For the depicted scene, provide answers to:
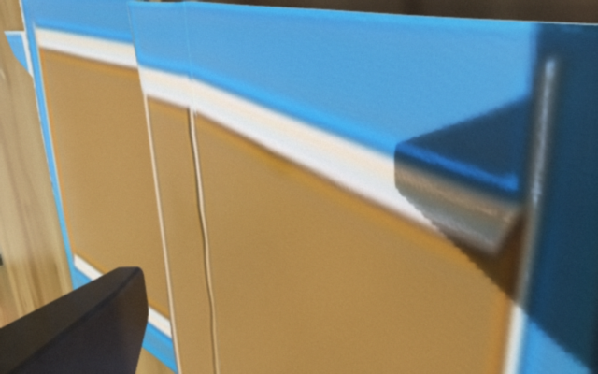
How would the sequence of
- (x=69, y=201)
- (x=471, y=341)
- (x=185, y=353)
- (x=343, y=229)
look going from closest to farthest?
(x=471, y=341)
(x=343, y=229)
(x=185, y=353)
(x=69, y=201)

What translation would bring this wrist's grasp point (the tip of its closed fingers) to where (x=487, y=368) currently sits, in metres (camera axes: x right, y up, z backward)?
(0.027, -0.020, -0.019)

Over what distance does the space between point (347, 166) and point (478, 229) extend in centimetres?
4.4

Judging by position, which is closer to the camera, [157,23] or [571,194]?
[571,194]

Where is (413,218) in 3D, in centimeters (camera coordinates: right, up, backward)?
(2.6, -0.7, -13.7)

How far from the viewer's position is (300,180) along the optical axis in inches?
6.98

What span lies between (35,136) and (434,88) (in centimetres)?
44.7

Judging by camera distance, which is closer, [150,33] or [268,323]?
[268,323]

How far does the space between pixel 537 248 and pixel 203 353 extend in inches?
8.29

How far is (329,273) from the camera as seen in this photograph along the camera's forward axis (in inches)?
6.96

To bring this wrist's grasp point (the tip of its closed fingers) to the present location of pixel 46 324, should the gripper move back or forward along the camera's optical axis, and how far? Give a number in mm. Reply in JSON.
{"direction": "back", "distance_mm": 28}

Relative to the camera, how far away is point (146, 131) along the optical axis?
34.3 cm

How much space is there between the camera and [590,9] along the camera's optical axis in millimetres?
155

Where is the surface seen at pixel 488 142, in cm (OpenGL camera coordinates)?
(3.5, 0.8, -11.3)

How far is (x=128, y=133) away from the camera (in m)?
0.360

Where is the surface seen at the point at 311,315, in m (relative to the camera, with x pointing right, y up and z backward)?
(0.004, -0.040, -0.192)

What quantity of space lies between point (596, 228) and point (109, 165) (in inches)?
13.30

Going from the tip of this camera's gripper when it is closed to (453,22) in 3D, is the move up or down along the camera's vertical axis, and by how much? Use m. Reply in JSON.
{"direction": "up", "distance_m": 0.049}

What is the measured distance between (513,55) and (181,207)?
0.195 m

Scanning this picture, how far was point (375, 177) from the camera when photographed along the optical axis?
146 millimetres

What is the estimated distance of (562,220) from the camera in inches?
4.05

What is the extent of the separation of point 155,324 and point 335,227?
0.886 feet

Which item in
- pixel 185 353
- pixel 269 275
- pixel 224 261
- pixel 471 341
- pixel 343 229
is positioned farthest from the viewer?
pixel 185 353

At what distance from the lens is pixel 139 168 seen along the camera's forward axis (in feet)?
1.182

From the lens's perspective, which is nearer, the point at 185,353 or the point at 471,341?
the point at 471,341

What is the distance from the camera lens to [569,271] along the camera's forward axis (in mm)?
104

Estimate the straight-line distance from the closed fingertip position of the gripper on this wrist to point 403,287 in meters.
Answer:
0.040
